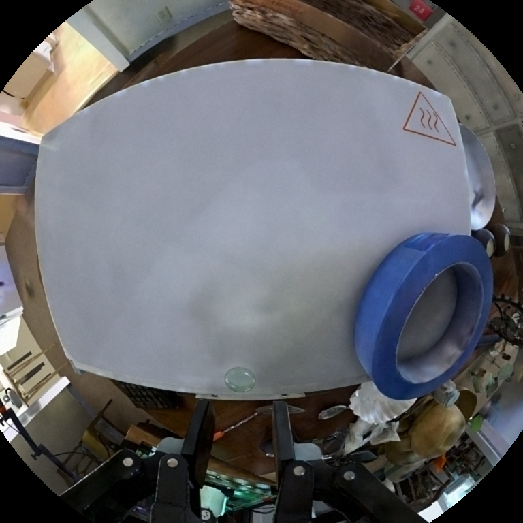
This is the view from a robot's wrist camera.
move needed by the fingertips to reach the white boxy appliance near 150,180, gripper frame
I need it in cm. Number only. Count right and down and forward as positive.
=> (-5.0, -12.3, 2.5)
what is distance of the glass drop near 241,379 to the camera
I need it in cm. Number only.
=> 11.2
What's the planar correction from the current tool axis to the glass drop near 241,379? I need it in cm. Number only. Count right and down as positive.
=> (-0.2, -1.0)
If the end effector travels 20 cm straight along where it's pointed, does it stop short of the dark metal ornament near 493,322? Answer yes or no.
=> No.
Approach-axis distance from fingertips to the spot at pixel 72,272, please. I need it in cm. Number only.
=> 2.5
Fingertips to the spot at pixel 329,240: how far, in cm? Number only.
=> 10.3
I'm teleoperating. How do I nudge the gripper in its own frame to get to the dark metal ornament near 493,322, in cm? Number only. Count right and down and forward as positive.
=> (41.2, 4.2, 9.8)
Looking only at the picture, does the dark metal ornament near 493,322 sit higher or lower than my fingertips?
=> Higher.
